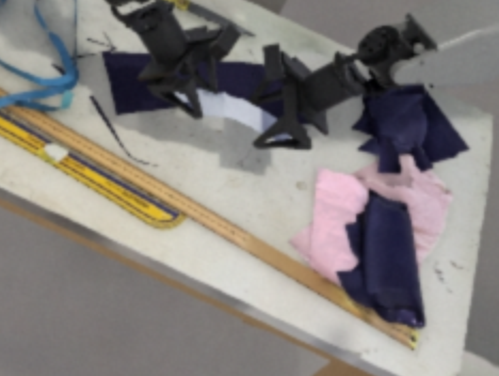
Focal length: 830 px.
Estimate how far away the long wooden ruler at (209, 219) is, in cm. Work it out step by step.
True size ~ 68.3 cm
Opposite edges: (13, 104), (416, 341)
Size in pixels = sqrt((416 - 13)**2 + (341 - 104)**2) = 468 px
Distance = focal length * true size / size in pixels = 830 * 68.3 / 468 = 121.1 cm
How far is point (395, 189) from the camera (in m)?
1.344
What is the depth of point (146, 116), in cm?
131.5
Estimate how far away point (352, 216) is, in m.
1.290
